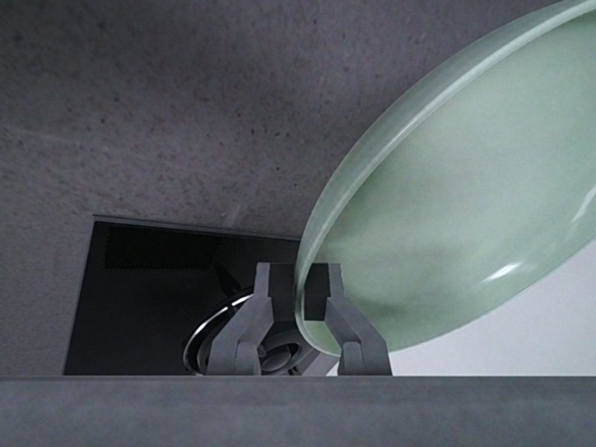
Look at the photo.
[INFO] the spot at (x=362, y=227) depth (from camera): 145 millimeters
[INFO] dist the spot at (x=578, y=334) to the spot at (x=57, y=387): 533 millimeters
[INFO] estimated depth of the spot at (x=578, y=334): 397 millimeters
